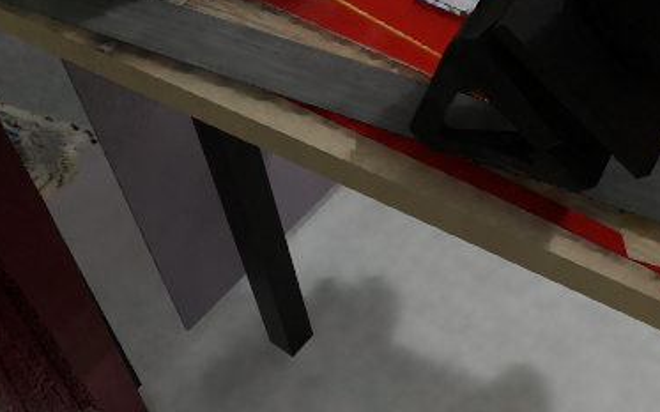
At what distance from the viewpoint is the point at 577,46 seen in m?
0.302

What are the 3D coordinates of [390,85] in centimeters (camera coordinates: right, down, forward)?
(2.4, -4.9, 42.3)

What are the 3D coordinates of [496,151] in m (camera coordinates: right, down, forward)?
(0.058, -0.019, 0.361)

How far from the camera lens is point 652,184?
37.4 centimetres

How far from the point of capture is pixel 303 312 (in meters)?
1.193

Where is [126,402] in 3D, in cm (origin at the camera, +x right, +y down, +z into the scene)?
(-21.4, 20.7, 115.3)

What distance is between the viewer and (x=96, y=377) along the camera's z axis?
3.537ft

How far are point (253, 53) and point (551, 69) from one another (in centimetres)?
18.2

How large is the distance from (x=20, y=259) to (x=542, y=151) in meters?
0.644

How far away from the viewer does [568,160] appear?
33.1cm

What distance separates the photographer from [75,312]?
0.988m

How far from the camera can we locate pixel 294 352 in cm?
122.1

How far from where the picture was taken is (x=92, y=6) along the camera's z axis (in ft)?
1.582

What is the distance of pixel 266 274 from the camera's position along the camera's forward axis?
3.583ft
